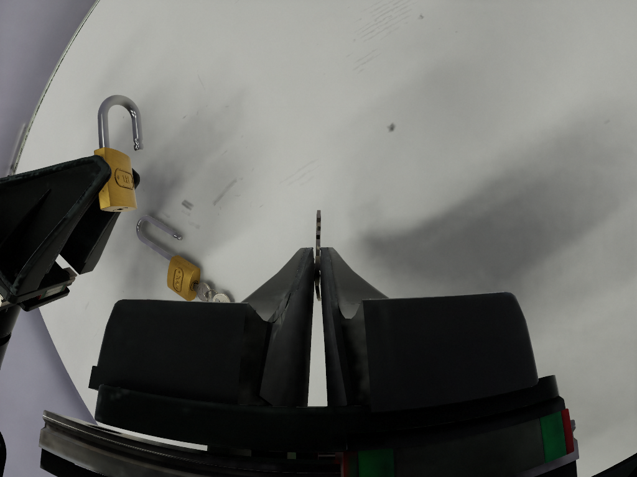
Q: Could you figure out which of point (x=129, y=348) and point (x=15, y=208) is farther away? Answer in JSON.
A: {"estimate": "point (x=15, y=208)"}
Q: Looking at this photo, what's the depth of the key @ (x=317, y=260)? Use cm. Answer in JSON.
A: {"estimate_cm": 14.4}
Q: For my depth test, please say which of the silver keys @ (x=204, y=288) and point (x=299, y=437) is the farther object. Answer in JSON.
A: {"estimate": "silver keys @ (x=204, y=288)"}
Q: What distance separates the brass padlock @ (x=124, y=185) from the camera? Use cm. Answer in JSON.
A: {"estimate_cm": 14.8}
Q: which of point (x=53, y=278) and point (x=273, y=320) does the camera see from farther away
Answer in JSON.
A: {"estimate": "point (x=53, y=278)"}
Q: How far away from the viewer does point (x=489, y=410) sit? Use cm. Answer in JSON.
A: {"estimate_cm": 2.8}
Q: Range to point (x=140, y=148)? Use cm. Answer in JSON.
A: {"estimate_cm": 15.7}
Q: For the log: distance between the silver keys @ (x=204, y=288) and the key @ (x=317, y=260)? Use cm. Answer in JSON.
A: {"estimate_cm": 13.0}
